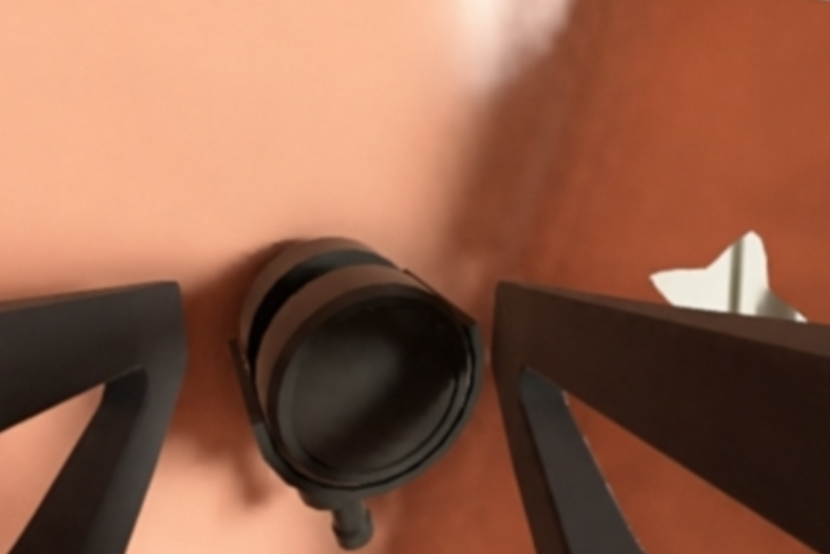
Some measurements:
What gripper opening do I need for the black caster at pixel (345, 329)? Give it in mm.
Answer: Somewhere near 43 millimeters.
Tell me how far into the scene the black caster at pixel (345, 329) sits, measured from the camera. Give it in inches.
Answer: The camera is 3.1 inches from the black caster at pixel (345, 329).
